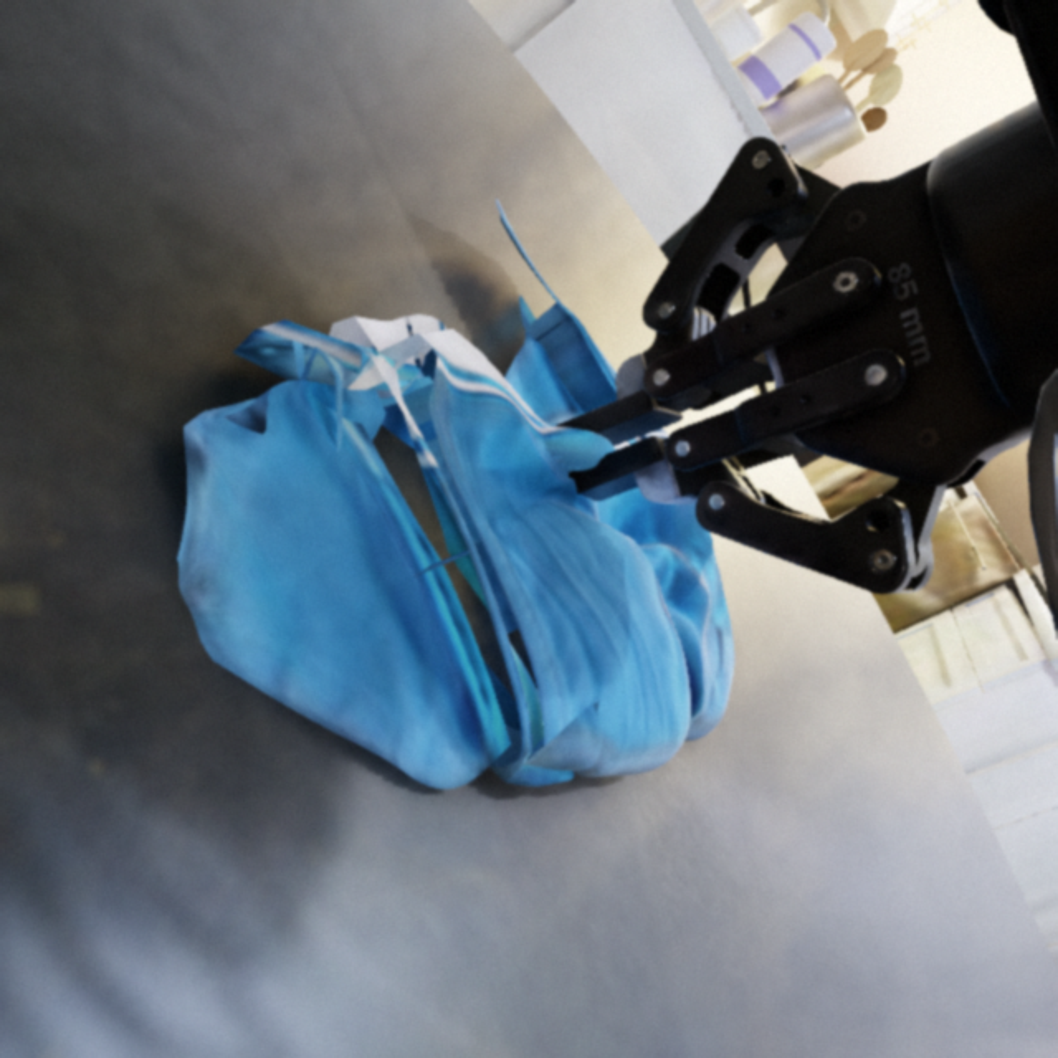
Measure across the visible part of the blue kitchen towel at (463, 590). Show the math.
Real size ~ 12.6 cm
Edges: (324, 334), (566, 781)
Size in pixels = sqrt((566 - 324)**2 + (781 - 334)**2) = 508 px
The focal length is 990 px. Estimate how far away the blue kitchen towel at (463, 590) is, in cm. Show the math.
Depth = focal length * real size / size in pixels = 990 * 12.6 / 508 = 24.6 cm
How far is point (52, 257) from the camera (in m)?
0.198
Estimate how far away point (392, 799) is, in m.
0.206
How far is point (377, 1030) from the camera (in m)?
0.172
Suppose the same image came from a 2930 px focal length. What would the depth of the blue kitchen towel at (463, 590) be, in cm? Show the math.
Depth = focal length * real size / size in pixels = 2930 * 12.6 / 508 = 72.7 cm
